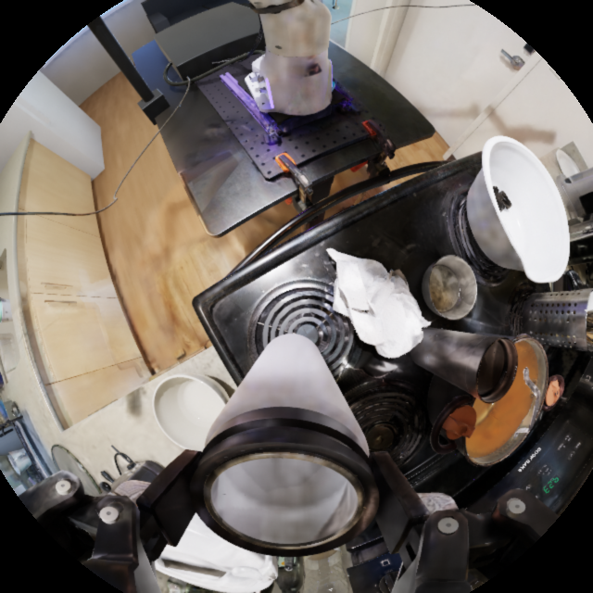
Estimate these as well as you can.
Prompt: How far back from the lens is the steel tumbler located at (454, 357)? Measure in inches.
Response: about 9 in

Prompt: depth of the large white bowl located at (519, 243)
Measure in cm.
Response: about 36 cm

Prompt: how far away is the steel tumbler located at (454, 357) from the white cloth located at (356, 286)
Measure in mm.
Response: about 156 mm

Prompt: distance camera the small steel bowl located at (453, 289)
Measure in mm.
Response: about 378 mm

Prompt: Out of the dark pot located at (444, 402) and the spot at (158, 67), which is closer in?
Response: the dark pot located at (444, 402)

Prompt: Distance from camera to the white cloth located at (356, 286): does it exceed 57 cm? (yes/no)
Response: no

